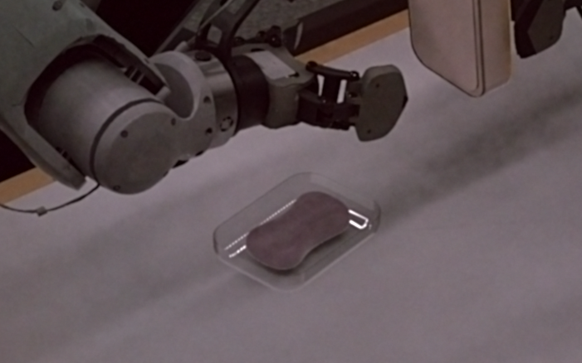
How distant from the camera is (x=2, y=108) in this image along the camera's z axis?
1.603 meters

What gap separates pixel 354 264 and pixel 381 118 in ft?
0.588

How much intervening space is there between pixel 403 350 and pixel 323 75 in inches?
9.21

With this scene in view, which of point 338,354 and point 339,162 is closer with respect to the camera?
point 338,354

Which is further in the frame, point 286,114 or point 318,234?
point 318,234

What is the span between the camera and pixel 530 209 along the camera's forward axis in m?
1.941

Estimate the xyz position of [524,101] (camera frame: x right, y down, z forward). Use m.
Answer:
(0.214, -0.073, 2.074)

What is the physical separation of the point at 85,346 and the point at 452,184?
37.1cm

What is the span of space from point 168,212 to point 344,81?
0.254 m

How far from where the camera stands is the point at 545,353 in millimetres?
1787

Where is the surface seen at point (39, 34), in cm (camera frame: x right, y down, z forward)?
(-17.7, -10.4, 160.0)

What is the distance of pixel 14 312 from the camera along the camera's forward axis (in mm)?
1832

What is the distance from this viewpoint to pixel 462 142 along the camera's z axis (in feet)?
6.630

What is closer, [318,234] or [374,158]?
[318,234]

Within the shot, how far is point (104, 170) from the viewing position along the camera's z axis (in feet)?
5.262

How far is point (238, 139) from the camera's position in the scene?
6.649 ft

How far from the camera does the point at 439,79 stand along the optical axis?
2104 millimetres

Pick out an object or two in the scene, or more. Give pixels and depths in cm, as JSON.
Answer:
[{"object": "soap bar", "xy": [281, 241], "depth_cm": 185.4}]
